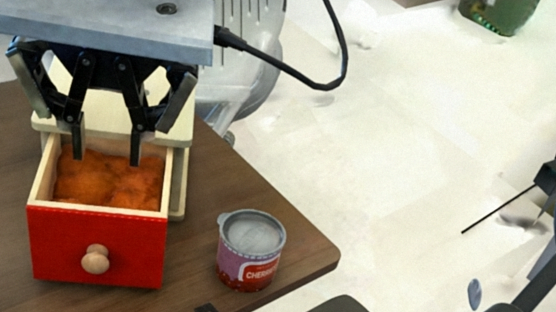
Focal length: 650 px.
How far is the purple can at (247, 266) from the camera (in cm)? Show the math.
Real size ≈ 6.0 cm
Edges: (216, 260), (275, 273)
Apparent size = √((275 − 216)² + (273 − 260)²) = 60 px
Depth = focal length × real size / apparent size = 650 × 6.0 / 60 = 65.0 cm
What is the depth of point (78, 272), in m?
0.594
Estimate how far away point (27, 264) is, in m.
0.619
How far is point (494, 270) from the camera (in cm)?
186.3
